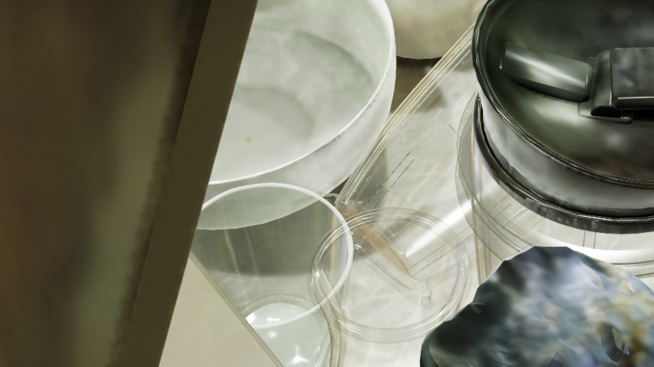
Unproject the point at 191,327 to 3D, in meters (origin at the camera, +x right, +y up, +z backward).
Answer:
(-0.041, -0.044, -0.417)

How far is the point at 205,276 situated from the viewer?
1.405ft

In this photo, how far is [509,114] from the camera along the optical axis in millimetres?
421

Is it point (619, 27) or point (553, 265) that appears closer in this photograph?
point (553, 265)

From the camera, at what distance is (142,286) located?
0.130 metres

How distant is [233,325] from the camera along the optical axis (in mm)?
415

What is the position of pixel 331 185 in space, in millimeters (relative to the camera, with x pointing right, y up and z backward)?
(2, -1, -631)

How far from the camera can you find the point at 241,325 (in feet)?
1.362

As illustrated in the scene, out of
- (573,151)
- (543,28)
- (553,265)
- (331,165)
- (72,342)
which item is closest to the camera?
(72,342)

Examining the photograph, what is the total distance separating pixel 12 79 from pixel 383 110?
488mm

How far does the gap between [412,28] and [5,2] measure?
55.8 cm

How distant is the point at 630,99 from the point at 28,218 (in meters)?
0.309

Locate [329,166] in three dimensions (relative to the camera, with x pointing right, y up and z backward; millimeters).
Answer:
(1, 7, -616)

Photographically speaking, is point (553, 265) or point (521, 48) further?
point (521, 48)

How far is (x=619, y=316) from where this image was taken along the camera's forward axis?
0.323 meters

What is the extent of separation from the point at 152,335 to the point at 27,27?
0.122ft

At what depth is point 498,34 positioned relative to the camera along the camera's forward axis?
0.444 metres

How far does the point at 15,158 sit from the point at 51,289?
0.016 m

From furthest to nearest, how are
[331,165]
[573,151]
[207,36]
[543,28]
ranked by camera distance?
1. [331,165]
2. [543,28]
3. [573,151]
4. [207,36]

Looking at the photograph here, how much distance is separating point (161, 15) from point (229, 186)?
479mm

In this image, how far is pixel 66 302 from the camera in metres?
0.143

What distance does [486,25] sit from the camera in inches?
17.32

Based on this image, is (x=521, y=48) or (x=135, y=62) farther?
(x=521, y=48)
